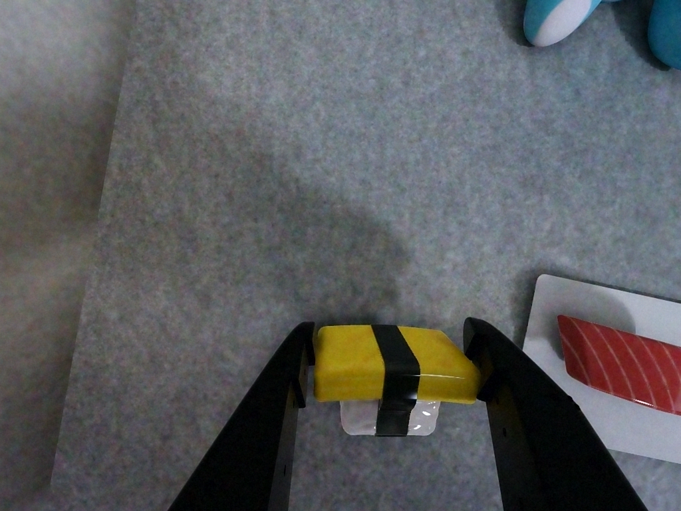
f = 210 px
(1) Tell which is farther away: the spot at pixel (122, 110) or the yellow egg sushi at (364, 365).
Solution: the spot at pixel (122, 110)
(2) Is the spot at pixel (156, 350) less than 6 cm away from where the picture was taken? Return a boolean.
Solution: false
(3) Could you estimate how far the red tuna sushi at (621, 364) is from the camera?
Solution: 6.6 cm
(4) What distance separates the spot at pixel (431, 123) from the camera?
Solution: 8.6 cm
